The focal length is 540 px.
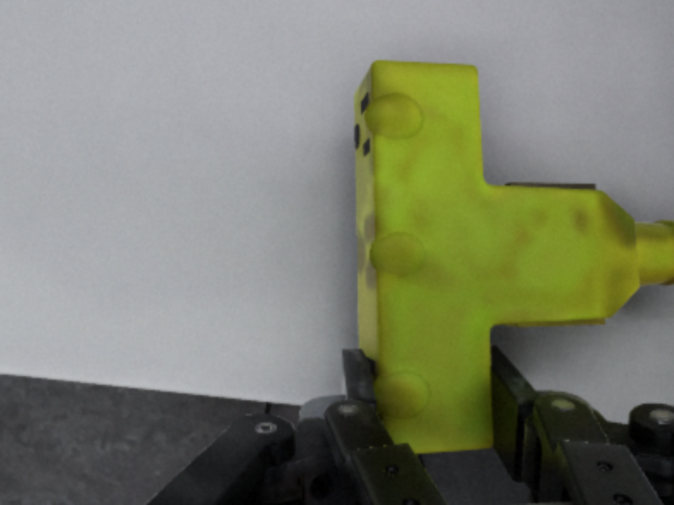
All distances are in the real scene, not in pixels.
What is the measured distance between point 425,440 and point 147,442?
2.945ft

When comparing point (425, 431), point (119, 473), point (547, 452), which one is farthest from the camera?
point (119, 473)

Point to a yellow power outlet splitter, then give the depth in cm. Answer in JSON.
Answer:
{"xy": [573, 253], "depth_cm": 15.8}

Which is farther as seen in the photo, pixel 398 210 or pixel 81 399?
pixel 81 399

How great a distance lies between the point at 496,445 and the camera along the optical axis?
0.484 feet

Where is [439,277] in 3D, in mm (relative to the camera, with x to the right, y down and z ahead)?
(28, 7, 149)

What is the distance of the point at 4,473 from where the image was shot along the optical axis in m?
0.91

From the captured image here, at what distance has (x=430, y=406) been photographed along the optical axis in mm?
146

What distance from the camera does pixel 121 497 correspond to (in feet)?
2.99

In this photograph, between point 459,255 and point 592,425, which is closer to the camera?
point 592,425

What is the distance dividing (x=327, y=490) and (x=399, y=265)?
5.9 centimetres

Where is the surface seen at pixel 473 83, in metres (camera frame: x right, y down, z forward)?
(0.038, -0.048, 0.155)

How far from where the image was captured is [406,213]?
0.15 m

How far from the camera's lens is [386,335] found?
0.476ft

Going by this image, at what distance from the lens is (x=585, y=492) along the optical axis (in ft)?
0.29

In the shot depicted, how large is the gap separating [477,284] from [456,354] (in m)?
0.02

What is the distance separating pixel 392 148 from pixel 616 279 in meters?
0.07

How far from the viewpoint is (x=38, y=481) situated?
35.82 inches
